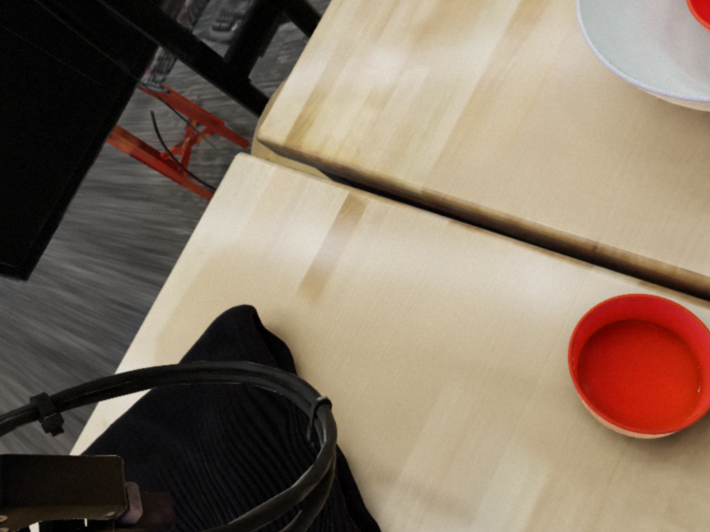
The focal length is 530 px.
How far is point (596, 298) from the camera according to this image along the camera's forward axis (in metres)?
0.288

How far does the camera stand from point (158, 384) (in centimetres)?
25.0

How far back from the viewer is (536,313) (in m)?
0.306

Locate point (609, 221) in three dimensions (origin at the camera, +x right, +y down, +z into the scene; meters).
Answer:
(0.147, -0.026, 0.297)

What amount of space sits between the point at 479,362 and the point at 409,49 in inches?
11.11

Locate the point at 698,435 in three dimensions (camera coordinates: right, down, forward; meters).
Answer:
(0.159, 0.079, 0.238)

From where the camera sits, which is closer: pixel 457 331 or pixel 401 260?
pixel 457 331

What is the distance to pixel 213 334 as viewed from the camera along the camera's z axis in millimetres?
403

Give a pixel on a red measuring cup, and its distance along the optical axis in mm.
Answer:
(640, 363), 255 mm

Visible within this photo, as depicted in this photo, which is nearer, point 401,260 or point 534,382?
point 534,382

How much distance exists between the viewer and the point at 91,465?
27.5 cm

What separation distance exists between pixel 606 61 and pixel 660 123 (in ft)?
0.258

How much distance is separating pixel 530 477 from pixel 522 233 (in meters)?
0.152

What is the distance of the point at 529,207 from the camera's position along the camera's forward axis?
1.091ft

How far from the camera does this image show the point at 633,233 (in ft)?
0.940

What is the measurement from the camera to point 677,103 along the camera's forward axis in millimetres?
232

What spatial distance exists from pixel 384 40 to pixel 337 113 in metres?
0.079
